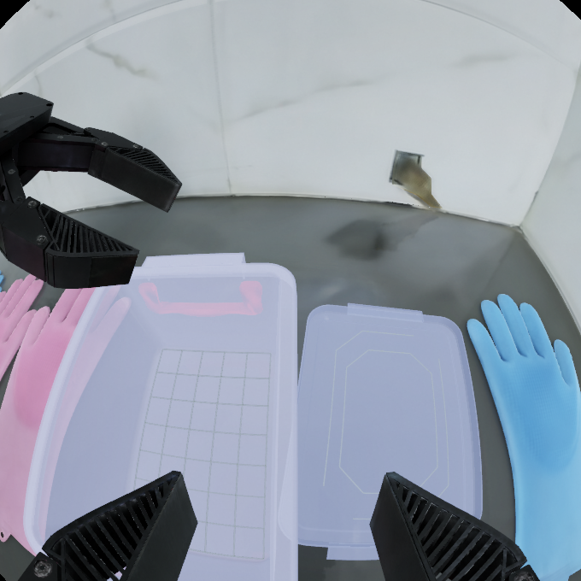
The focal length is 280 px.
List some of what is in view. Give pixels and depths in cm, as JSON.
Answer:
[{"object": "blue glove", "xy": [560, 451], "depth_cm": 13.0}]

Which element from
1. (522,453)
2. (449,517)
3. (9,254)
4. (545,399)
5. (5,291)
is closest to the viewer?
(449,517)

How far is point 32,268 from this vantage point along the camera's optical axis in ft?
0.31

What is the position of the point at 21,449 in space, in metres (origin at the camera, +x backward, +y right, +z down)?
(-0.140, -0.258, 0.147)

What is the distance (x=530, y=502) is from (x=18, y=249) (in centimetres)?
37.7

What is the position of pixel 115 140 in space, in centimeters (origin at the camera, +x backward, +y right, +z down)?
(-15.1, -12.5, -10.8)

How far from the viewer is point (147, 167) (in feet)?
0.52

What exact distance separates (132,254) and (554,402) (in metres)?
0.35

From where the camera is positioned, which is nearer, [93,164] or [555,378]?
[93,164]

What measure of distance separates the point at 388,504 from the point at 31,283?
0.48m

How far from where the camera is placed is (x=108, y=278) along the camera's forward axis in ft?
0.40

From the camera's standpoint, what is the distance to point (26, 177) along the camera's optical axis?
121 millimetres

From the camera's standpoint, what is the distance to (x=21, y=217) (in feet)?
0.28

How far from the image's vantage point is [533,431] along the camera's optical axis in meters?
0.15

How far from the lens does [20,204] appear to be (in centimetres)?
8.6

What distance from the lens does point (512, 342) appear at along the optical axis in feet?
0.69

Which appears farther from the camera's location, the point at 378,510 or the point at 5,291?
the point at 5,291

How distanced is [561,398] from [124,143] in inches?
17.27
